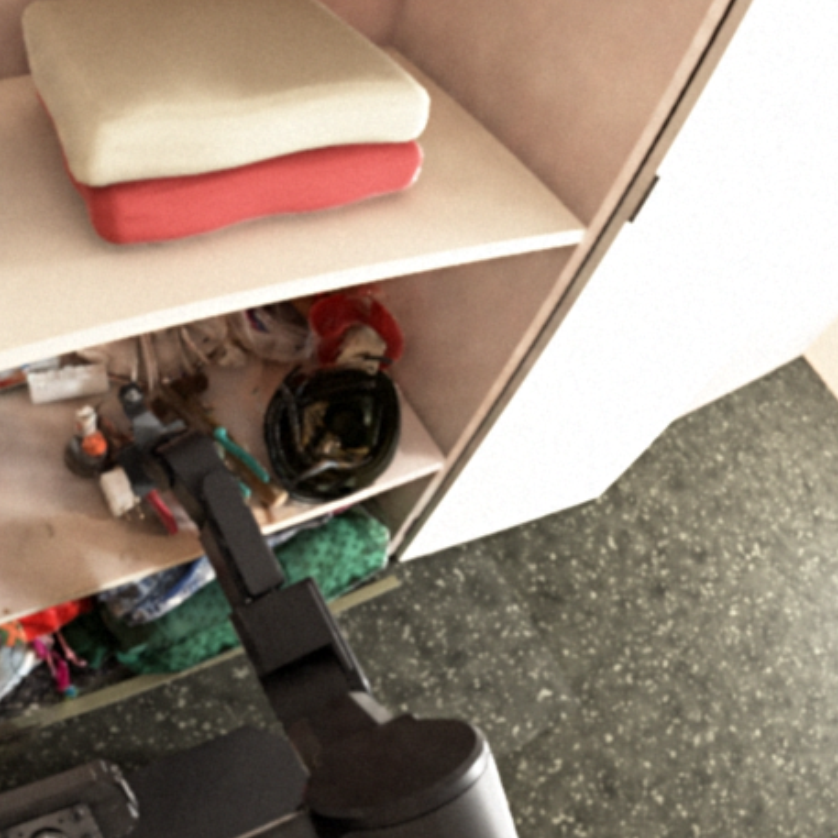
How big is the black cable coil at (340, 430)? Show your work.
Actual size ≈ 21.8 cm
Edge pixels: (264, 440), (401, 423)
Size in pixels = √((401 − 264)² + (440 − 423)²) = 138 px
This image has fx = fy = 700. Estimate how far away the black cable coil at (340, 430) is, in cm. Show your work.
Distance = focal length × actual size / size in pixels = 700 × 21.8 / 138 = 110.6 cm
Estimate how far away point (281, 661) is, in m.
0.73
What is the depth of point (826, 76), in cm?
59.3
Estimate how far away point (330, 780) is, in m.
0.40
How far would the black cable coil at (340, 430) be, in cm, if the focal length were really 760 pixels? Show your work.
Distance = focal length × actual size / size in pixels = 760 × 21.8 / 138 = 120.1 cm
